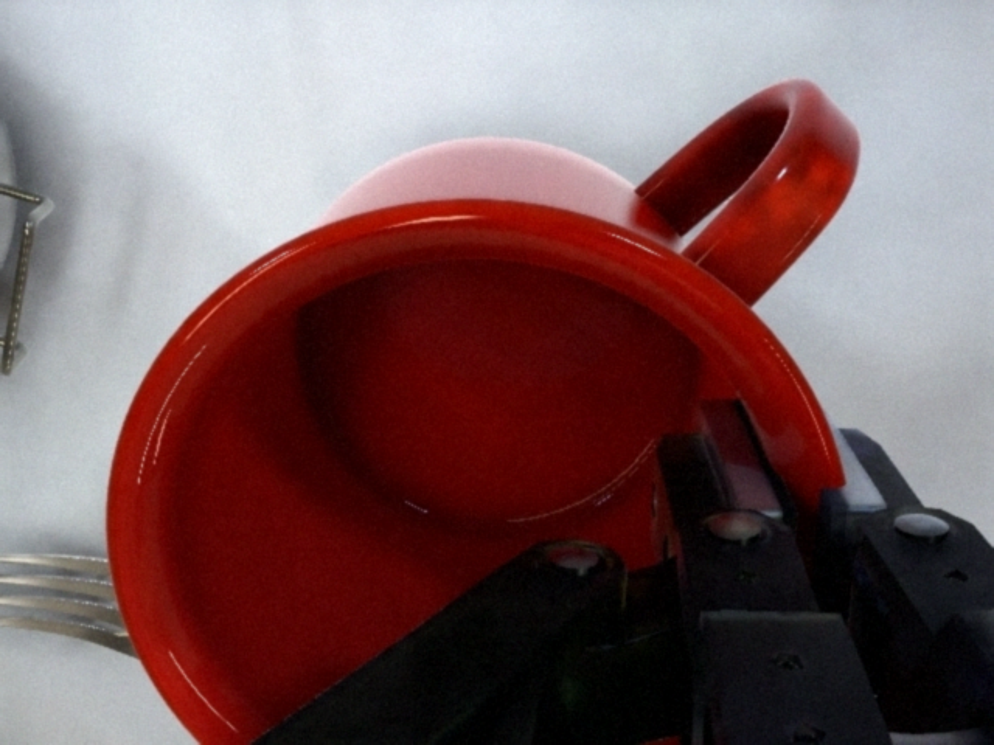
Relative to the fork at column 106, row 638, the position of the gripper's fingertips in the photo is higher.
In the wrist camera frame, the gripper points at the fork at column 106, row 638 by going down.
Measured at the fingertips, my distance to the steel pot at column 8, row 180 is 16.1 cm.
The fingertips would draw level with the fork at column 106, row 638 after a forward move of 8.3 cm.
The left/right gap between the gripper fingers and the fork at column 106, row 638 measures 13.5 cm left.
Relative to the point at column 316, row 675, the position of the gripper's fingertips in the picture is higher.
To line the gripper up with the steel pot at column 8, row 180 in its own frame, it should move 13.9 cm left and 2.4 cm up.
